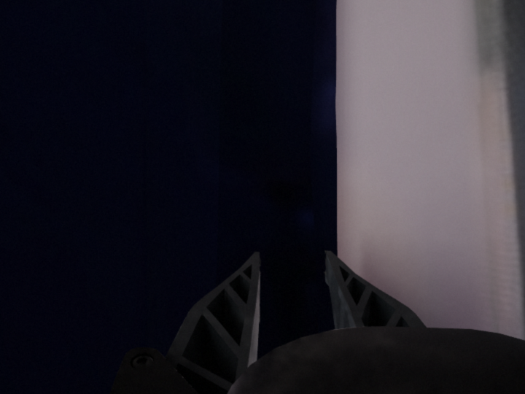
Is the gripper currently to the right of the spot at pixel x=79, y=329, so that it must move left?
Answer: Yes.
What's the range from the camera to the spot at pixel x=79, y=329? (in millimeters) Reply in plain English.
Answer: 226mm or so.
Up or down in the image to point at the spot at pixel x=79, y=329? Reply in plain English.
Answer: That's a move down.
